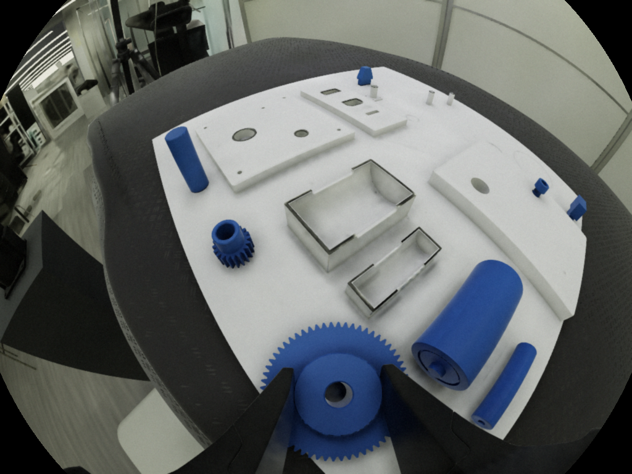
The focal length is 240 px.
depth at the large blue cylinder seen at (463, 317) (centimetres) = 7.8
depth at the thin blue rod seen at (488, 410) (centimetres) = 6.7
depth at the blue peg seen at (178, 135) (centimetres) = 11.8
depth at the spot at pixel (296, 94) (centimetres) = 24.8
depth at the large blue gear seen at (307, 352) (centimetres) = 9.1
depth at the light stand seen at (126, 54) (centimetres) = 36.5
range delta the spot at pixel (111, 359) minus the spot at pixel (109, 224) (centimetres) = 8.7
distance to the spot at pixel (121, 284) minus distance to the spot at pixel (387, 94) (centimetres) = -13.3
